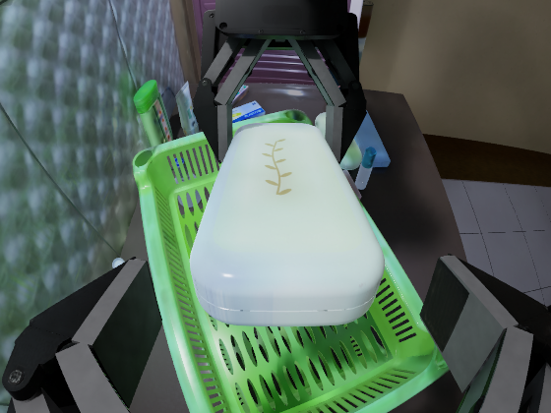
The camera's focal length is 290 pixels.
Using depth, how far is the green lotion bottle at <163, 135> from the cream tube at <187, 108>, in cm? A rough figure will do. approx. 7 cm
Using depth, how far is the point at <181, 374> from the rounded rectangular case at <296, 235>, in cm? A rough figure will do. approx. 16 cm
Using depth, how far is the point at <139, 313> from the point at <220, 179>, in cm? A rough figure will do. approx. 7 cm
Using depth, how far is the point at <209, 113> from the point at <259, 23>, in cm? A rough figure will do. approx. 7 cm
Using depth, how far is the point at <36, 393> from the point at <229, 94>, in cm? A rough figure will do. approx. 17 cm
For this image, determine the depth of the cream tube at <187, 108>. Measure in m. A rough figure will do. approx. 0.53 m
